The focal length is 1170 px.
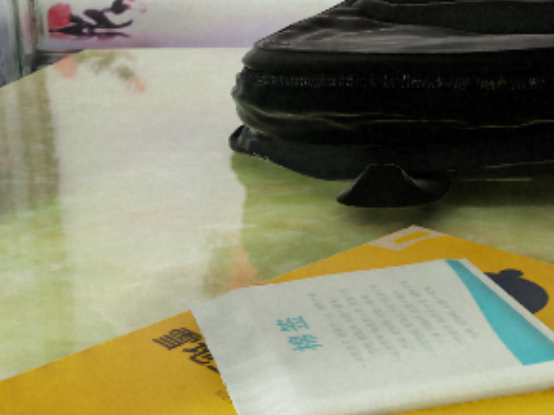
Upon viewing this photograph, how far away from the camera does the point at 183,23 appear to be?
1030 millimetres

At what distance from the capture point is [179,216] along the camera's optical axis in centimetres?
57.0

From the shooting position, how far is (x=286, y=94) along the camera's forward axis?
570mm

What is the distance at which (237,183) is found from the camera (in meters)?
0.616

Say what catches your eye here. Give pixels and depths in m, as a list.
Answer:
- black bag (492, 27): 0.688 m

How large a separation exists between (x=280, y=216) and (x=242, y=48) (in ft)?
1.448

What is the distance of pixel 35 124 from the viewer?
2.514ft

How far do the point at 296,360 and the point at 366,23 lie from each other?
0.382 metres

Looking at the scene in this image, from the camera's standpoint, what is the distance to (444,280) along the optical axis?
1.365 feet

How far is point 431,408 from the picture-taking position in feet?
1.141

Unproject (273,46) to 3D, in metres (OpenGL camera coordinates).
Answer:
(-0.002, 0.084, -0.608)

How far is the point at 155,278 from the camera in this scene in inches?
19.38

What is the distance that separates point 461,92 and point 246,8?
516 mm

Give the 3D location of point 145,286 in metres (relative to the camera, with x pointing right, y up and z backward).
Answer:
(-0.055, -0.033, -0.485)
